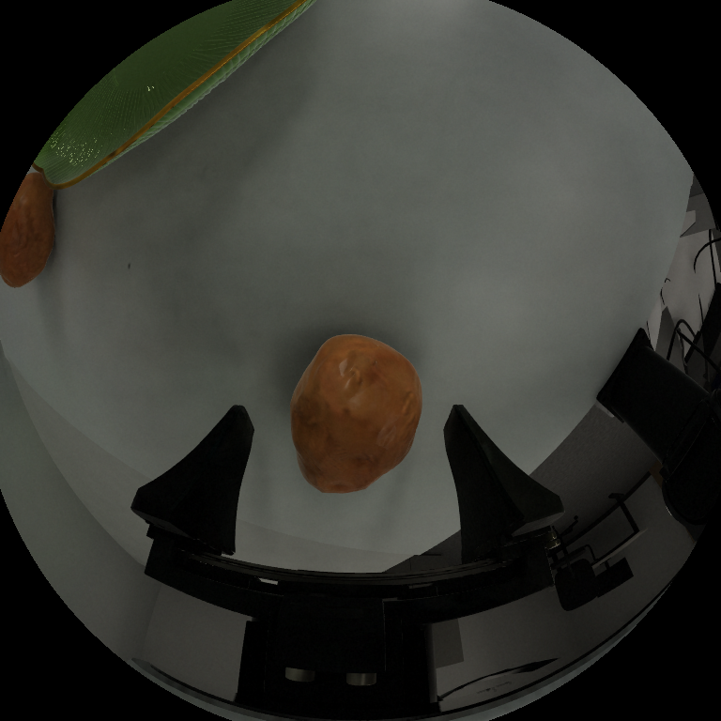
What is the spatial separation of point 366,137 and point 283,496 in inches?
10.91

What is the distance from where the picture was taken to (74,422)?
19.5 cm

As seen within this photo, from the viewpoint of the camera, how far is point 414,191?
106mm

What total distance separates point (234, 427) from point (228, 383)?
0.060m

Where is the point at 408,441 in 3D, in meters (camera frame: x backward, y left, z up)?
(-0.109, -0.021, -0.035)

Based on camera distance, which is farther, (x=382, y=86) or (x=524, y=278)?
(x=524, y=278)

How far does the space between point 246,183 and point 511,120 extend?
14.3cm

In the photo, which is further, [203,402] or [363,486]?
[203,402]

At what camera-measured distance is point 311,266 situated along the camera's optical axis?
0.408 feet

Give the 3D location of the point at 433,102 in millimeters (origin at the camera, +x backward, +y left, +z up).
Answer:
(-81, -36, 126)

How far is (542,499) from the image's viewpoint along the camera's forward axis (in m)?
0.064

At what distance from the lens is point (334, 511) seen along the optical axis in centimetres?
23.2

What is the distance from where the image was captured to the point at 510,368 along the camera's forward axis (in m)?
0.153

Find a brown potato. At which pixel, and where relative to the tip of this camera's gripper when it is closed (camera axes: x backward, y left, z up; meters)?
[360, 424], offset (0.030, -0.006, 0.005)

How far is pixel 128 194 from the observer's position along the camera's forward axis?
0.308ft

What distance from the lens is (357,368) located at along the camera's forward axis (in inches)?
4.09

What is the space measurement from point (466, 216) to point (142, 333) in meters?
0.214

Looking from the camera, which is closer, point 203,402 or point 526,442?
point 203,402
